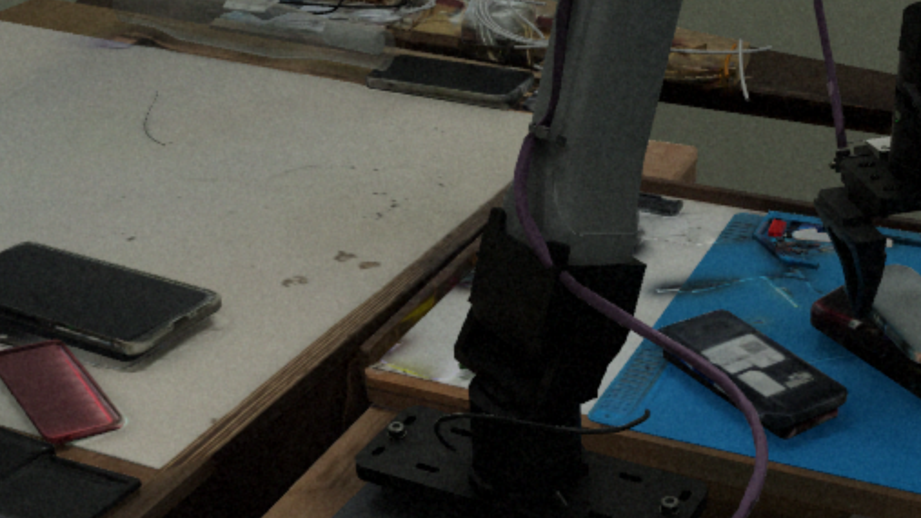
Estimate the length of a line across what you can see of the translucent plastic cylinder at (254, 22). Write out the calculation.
Physical size: about 5.5 cm
Edge pixels: (249, 54), (258, 0)
Size in pixels = sqrt((258 - 249)^2 + (54 - 0)^2) = 55 px
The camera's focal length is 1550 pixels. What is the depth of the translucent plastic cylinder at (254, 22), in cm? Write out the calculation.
Distance from the camera = focal length * physical size / size in pixels = 1550 * 5.5 / 55 = 155.0 cm
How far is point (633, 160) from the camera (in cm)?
80.5
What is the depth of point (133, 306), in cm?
107.8
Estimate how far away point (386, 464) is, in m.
0.898
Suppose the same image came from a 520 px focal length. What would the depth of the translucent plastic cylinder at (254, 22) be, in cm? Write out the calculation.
Distance from the camera = focal length * physical size / size in pixels = 520 * 5.5 / 55 = 52.0 cm
